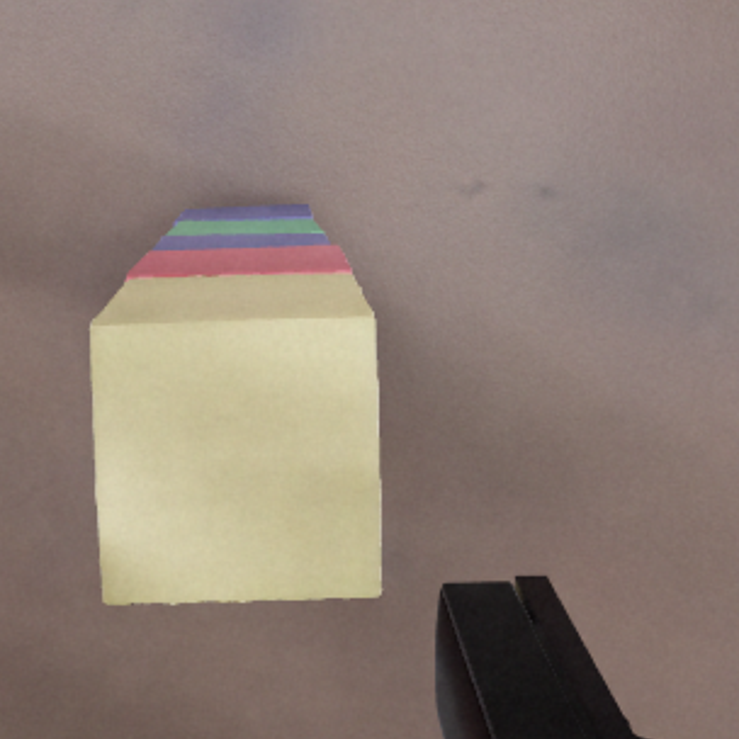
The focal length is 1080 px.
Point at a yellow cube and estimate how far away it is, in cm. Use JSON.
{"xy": [261, 494], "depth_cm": 22.7}
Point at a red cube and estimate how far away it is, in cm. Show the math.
Pixel: (297, 258)
Opposite edges: (133, 266), (347, 259)
Span in pixels = √((347 - 133)² + (266 - 259)²) = 214 px
True span ≈ 5.9 cm
Distance = focal length × true span / span in pixels = 1080 × 5.9 / 214 = 29.8 cm
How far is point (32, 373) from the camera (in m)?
0.521
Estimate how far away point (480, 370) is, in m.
0.519
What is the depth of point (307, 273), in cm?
28.0
